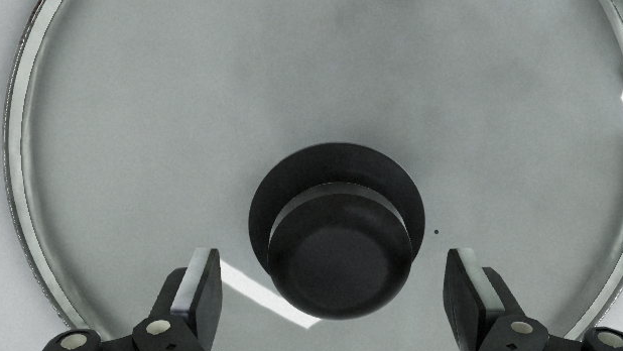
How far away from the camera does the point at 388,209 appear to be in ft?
0.548

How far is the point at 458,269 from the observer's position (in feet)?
0.534

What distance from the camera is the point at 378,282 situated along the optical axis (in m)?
0.170

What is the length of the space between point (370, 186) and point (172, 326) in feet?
0.253

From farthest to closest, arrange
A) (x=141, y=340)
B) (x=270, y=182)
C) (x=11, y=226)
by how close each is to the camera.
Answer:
(x=11, y=226), (x=270, y=182), (x=141, y=340)

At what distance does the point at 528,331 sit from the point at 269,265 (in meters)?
0.076

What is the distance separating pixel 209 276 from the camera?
160 mm

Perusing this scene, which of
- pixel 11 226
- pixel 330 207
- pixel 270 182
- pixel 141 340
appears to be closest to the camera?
pixel 141 340

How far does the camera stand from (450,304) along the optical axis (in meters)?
0.172

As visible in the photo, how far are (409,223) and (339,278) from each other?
0.035 m

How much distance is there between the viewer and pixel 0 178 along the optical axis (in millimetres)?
222

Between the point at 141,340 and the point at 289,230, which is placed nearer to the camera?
the point at 141,340

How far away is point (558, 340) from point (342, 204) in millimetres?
66

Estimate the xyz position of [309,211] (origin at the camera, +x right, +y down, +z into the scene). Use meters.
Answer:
(0.000, 0.010, 0.164)

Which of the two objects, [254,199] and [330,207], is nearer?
[330,207]

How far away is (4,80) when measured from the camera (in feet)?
0.682

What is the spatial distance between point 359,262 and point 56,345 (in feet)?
0.272

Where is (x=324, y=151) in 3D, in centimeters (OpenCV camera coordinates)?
(0.4, -0.8, 18.2)

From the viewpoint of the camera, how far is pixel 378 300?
17.3cm

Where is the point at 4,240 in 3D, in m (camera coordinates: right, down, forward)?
(-0.126, 0.027, 0.233)

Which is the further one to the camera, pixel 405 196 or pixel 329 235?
pixel 405 196

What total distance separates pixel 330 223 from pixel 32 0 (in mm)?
132

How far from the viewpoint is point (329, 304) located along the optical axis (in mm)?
173
